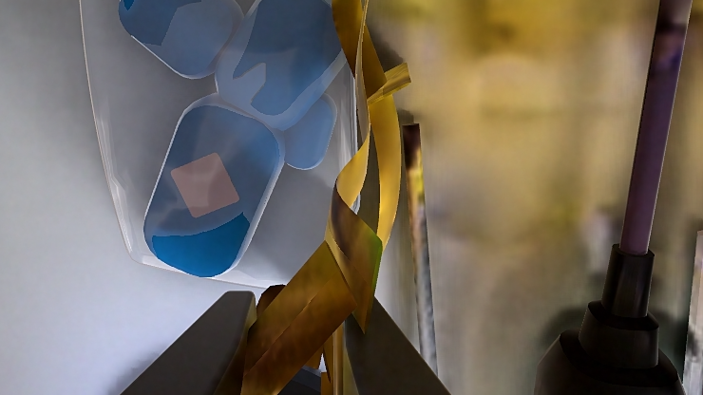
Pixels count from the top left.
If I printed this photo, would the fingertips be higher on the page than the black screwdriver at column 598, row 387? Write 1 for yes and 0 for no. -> 1.
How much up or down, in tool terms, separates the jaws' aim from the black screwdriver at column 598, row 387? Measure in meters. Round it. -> Down 0.04 meters.
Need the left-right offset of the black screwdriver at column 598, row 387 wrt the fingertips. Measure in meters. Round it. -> Right 0.06 meters.
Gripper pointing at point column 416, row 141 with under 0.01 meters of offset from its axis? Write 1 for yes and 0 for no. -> 0
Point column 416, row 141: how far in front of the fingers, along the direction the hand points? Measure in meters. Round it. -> 0.06 meters.
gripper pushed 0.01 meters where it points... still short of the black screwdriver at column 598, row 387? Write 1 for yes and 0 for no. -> 1
